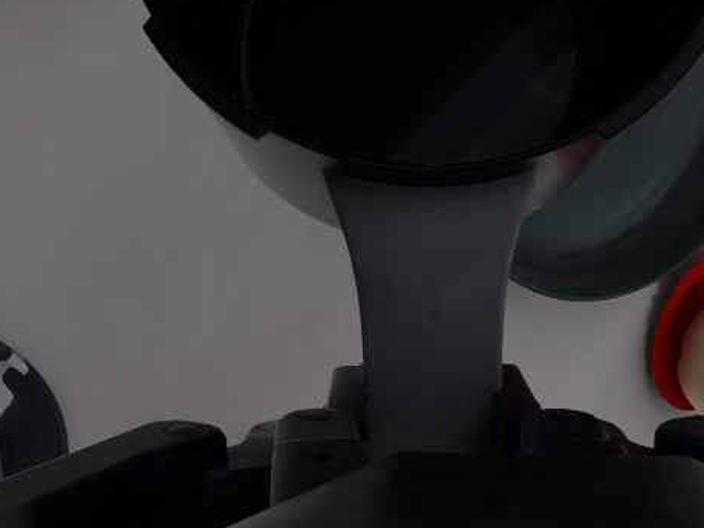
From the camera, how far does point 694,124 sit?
0.507 m

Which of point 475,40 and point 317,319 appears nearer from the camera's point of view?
point 475,40

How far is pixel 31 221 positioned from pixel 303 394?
0.449 feet

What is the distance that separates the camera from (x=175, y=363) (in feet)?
1.233

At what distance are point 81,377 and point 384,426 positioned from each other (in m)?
0.214

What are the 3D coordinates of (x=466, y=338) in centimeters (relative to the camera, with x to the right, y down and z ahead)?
(2.0, 1.3, 17.0)

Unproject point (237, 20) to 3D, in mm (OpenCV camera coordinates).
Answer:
(-29, -63, 259)

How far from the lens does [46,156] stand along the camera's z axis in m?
0.330

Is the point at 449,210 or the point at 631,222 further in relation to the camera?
the point at 631,222

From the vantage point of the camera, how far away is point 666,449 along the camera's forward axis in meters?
0.136

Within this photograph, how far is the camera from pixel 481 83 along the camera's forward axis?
25.5 centimetres

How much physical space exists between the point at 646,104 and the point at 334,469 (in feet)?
0.307

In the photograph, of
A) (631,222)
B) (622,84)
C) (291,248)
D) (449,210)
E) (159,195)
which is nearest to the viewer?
(449,210)

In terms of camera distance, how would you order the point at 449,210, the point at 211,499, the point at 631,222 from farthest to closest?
1. the point at 631,222
2. the point at 449,210
3. the point at 211,499

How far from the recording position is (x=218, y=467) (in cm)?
13.9

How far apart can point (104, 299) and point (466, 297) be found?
0.692ft

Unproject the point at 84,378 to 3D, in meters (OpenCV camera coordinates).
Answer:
(-0.095, 0.041, 0.356)

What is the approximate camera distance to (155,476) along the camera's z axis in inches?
5.12

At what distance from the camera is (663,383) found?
548 mm

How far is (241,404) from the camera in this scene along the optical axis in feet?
1.304

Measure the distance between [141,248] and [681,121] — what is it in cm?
29.0

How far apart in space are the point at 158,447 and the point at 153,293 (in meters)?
0.236

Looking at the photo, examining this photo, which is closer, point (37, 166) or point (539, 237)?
point (37, 166)
